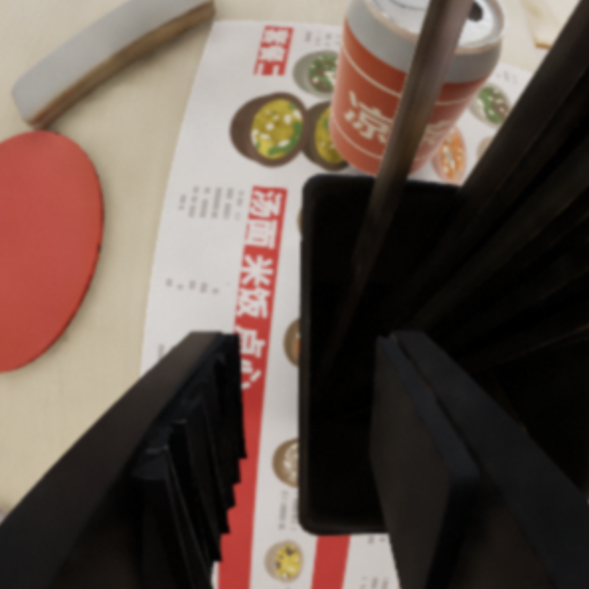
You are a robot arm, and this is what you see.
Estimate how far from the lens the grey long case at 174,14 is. 233 mm.
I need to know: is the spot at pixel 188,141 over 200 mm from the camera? Yes.
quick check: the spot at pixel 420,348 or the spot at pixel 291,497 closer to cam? The spot at pixel 420,348.
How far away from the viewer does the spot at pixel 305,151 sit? 235 mm.
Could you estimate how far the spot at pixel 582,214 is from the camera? 75 mm.
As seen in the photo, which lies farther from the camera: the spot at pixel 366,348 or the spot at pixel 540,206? The spot at pixel 366,348.
